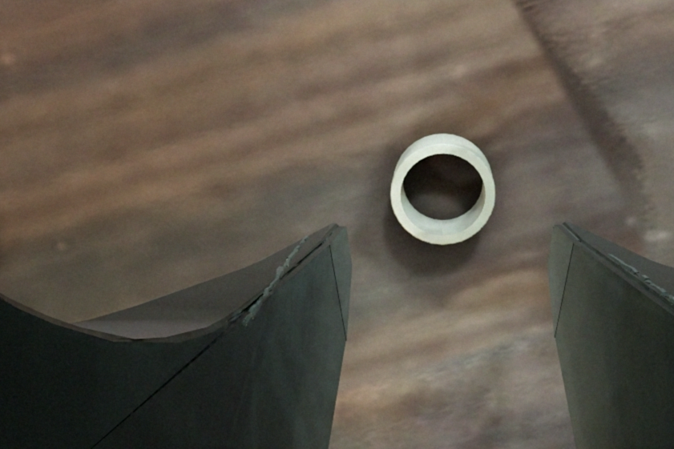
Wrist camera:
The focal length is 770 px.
The forward distance from the fingertips along the gripper's axis to the pipe ring at pixel (454,229) is 1.9 centimetres.
The distance from the fingertips to the point at (40,82) is 9.5 centimetres.
